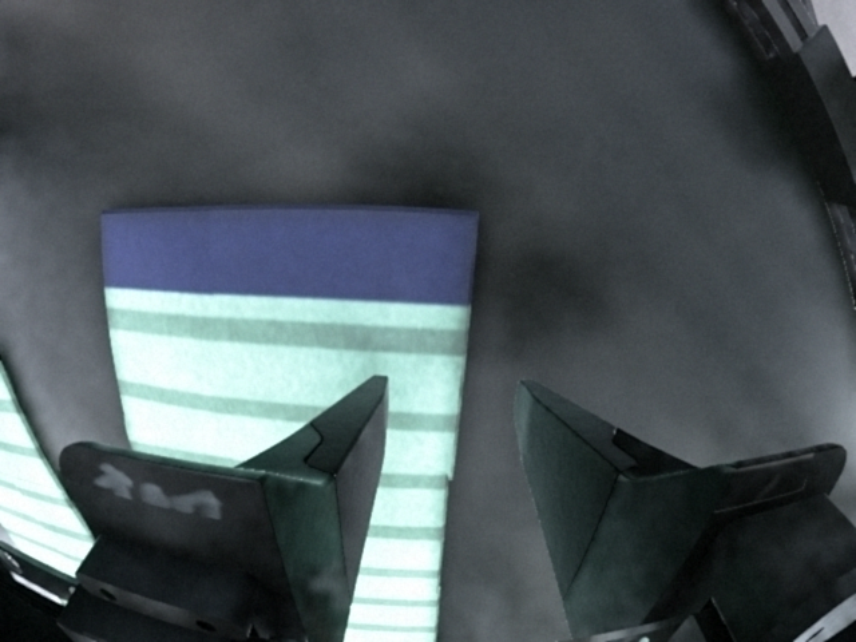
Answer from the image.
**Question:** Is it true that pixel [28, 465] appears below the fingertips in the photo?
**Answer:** yes

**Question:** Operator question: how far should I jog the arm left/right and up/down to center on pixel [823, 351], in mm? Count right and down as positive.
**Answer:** [159, -4]

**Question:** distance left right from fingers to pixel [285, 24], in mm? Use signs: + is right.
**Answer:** -44

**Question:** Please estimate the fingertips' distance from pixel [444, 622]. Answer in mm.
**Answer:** 142

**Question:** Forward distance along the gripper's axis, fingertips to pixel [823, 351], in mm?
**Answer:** 10

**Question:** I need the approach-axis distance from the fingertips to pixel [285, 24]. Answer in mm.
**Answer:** 15

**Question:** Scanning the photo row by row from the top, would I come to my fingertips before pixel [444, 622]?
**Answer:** yes

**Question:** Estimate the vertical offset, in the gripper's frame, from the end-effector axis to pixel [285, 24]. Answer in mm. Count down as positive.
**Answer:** -101

